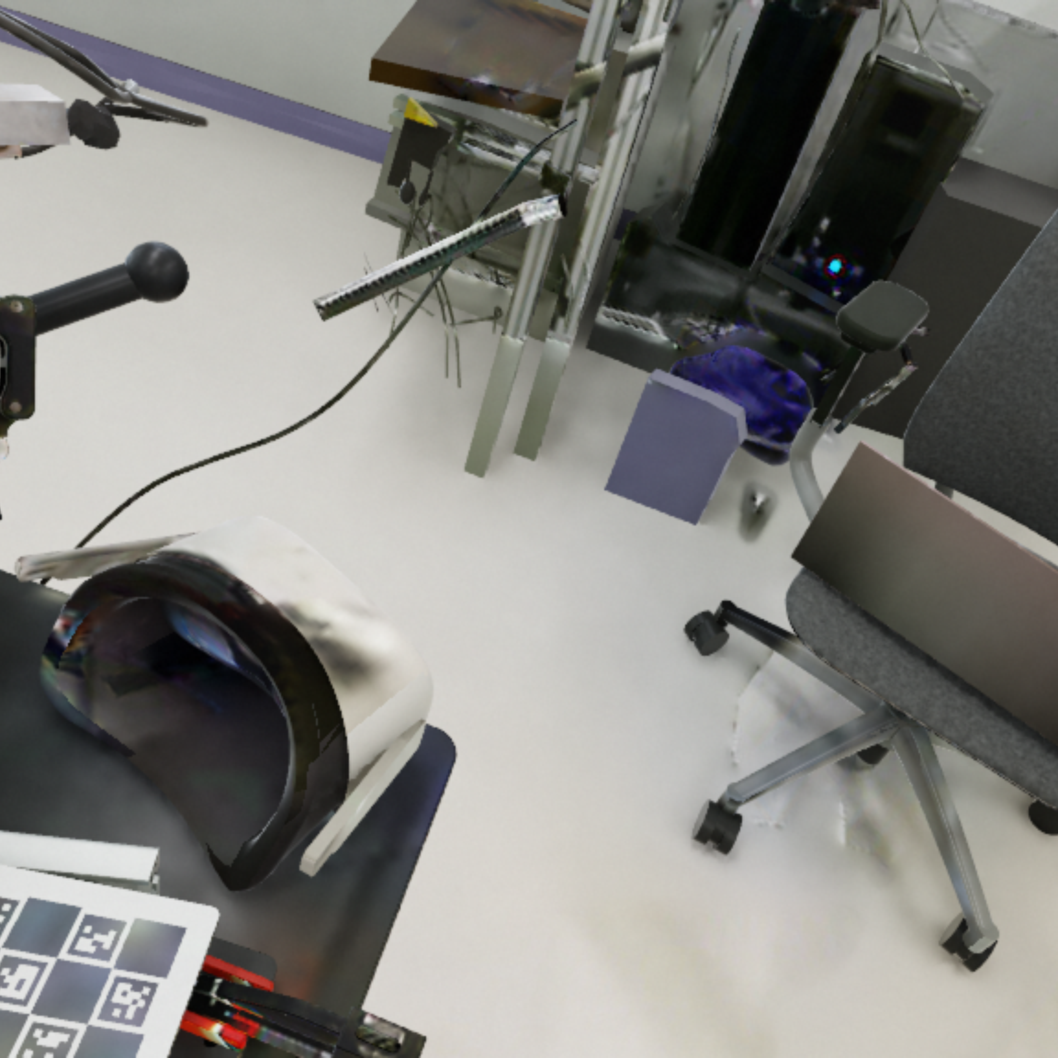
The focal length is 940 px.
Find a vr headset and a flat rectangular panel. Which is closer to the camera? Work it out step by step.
Vr headset: pixel (265, 636), depth ~ 43.8 cm
Flat rectangular panel: pixel (981, 601), depth ~ 115.8 cm
Comparison: 43.8 < 115.8
Closer: vr headset
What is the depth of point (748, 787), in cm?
138.9
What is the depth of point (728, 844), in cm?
137.7
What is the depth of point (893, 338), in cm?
132.7
